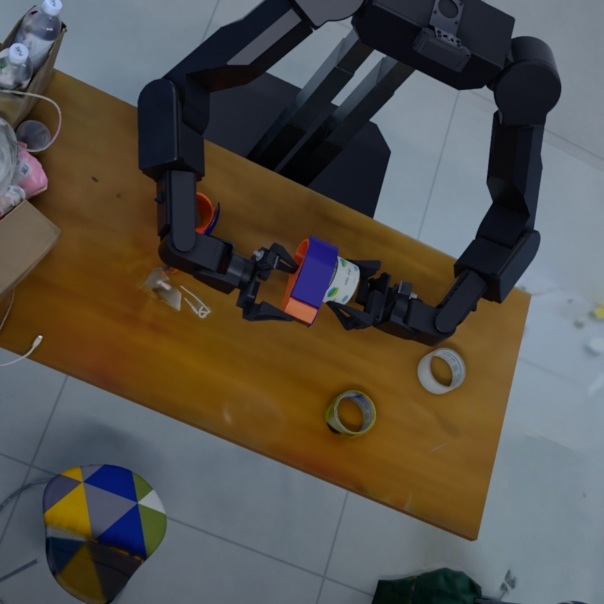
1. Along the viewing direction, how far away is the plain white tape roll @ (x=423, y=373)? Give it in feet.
7.4
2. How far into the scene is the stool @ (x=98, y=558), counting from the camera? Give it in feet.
7.4
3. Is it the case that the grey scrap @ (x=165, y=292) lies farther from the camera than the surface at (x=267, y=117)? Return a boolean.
false
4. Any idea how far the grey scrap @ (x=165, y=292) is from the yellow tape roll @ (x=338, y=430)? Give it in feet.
1.4
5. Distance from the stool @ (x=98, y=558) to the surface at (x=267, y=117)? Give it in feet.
4.1
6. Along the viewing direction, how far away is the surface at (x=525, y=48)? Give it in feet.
6.6
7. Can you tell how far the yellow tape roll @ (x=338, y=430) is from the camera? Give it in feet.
7.0
